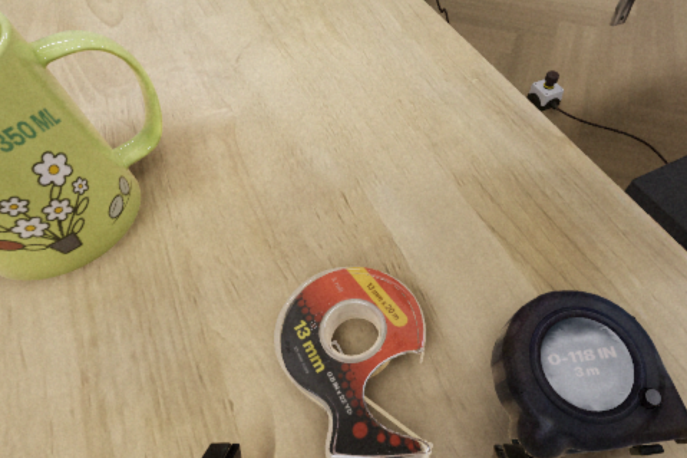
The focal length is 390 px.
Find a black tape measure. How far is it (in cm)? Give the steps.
Position in the image: (577, 376)
Opposite edges: (502, 405), (659, 356)
Size in the image = √((659 − 502)² + (405 − 356)²) = 164 px
Real size ≈ 6.1 cm
Distance = focal length × real size / size in the image = 390 × 6.1 / 164 = 14.5 cm
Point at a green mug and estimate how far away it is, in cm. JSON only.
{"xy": [16, 174], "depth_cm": 15.9}
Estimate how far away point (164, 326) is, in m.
0.189
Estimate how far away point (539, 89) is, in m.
1.248
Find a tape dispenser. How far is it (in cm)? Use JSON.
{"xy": [392, 310], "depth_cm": 17.7}
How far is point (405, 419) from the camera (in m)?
0.167
